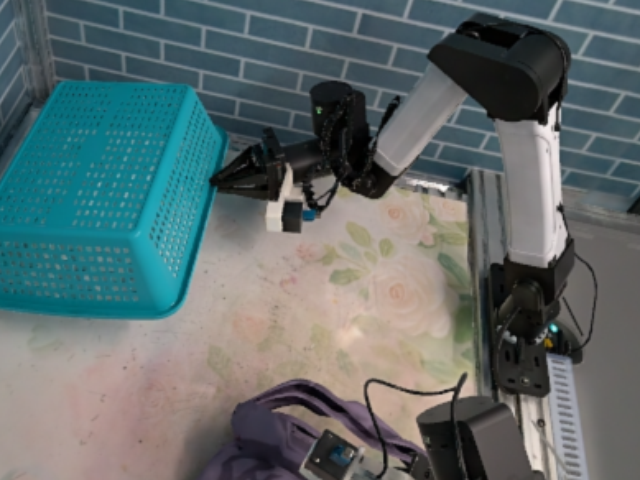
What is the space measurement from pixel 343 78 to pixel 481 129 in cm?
23.6

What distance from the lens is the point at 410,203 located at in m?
1.06

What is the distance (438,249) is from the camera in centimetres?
101.3

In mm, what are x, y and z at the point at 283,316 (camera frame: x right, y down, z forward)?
(-48, 102, 886)

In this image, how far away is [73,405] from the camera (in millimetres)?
756

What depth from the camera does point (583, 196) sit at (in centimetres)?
116.3

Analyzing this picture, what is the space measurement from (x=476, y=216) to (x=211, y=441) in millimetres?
554

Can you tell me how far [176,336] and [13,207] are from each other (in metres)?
0.25

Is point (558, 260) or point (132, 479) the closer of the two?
point (132, 479)

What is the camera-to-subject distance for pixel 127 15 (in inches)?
38.13

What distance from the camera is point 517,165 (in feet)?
2.45

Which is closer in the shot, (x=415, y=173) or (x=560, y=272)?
(x=560, y=272)

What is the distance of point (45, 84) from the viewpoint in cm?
103.8

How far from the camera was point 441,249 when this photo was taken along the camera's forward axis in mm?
1015

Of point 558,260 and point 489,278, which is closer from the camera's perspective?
point 558,260

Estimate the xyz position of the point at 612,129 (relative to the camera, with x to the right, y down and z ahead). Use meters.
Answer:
(0.448, -0.170, 1.042)

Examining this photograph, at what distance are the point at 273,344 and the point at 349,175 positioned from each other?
0.24 meters
